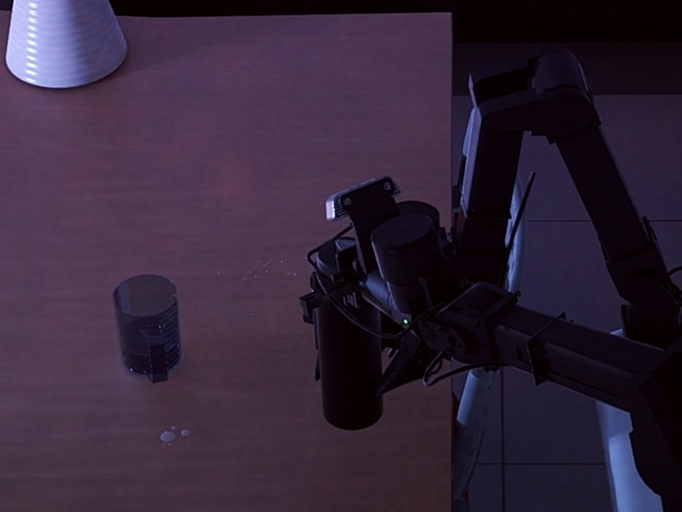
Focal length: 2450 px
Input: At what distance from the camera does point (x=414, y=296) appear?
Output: Around 2.31 m.
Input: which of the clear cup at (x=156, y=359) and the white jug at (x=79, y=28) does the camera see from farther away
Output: The white jug is further away.
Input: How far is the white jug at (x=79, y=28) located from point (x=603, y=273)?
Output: roughly 1.21 m
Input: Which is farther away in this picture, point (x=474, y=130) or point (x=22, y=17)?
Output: Point (x=22, y=17) is the farther one.
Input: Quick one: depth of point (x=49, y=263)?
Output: It's roughly 2.99 m from the lens.
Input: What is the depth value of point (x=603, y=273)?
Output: Estimated at 4.11 m.
